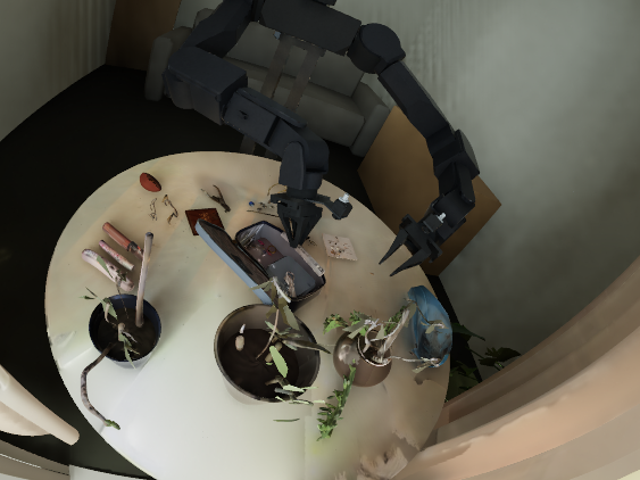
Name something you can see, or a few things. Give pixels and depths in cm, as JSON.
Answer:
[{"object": "potted plant", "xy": [113, 329], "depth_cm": 36.1}, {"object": "white earring card", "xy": [332, 247], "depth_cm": 75.6}]

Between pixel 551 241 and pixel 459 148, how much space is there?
1166mm

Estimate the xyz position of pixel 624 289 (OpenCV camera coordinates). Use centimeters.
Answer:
(45.3, 7.1, 30.4)

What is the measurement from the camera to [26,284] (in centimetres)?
90.6

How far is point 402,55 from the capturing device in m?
0.736

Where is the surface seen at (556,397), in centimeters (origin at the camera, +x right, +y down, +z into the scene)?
(28.8, 19.0, 27.0)

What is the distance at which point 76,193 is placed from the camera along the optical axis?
1345 millimetres

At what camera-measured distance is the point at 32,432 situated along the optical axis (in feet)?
1.606

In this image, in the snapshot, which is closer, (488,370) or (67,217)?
(67,217)

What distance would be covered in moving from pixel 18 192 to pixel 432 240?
77.91 inches

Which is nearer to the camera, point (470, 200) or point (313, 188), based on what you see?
point (313, 188)

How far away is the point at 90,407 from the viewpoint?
234mm

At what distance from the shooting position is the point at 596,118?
114.5 centimetres

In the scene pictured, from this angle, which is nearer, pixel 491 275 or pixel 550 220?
pixel 550 220

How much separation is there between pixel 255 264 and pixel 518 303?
1606 mm

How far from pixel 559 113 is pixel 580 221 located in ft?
2.221

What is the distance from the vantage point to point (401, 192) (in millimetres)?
2146

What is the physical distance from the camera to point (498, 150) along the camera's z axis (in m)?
1.828
